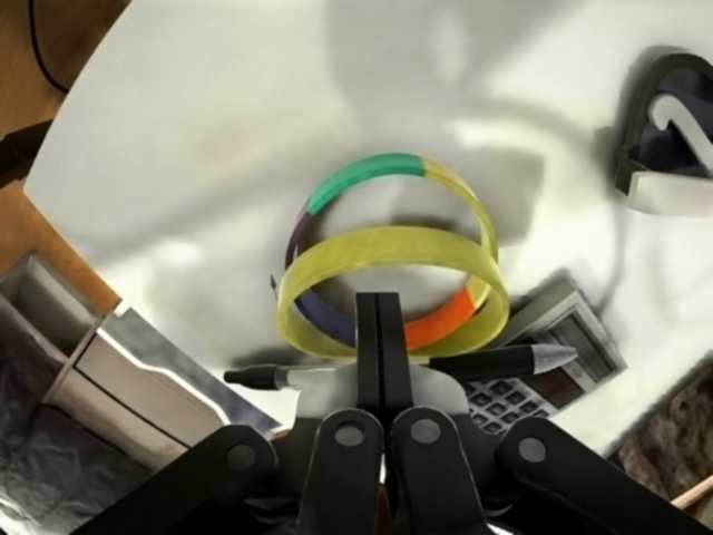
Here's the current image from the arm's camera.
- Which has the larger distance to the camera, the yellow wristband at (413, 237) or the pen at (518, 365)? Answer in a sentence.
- Of the yellow wristband at (413, 237) and the pen at (518, 365), the camera is farther from the pen.
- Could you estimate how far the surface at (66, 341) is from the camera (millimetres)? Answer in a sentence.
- The distance between the lens and the surface at (66, 341) is 1261 mm.
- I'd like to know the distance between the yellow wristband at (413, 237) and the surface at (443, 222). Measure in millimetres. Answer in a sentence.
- Taking depth into account, the yellow wristband at (413, 237) and the surface at (443, 222) are 28 mm apart.
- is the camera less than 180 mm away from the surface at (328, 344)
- Yes.
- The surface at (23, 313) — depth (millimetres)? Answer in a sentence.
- As far as I can tell, the surface at (23, 313) is 1149 mm from the camera.
